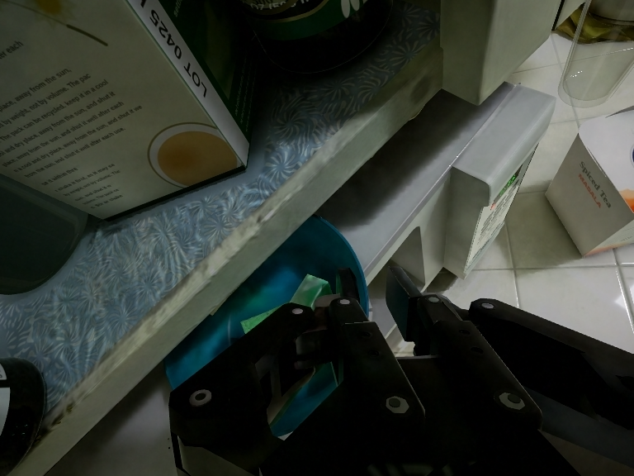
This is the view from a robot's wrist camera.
Distance to the surface at <213, 91> exceeds distance to the surface at <612, 471> by how much? Answer in a sentence.
=> The surface at <213, 91> is 8.0 centimetres farther back.
Next, the distance between the surface at <204, 427> and the surface at <238, 409>. Answer in a sentence.
=> It's about 0.9 centimetres.
Who's farther from the camera here, the surface at <92, 28> or the surface at <123, 108>? Answer in a sentence.
=> It would be the surface at <123, 108>.
camera to the surface at <204, 427> distance pls
Tell me briefly.
=> About 7.4 centimetres from the camera.
Compare the surface at <415, 249> with the surface at <238, 409>: which one is closer to the camera? Tell me briefly.
=> The surface at <238, 409>, it seems.
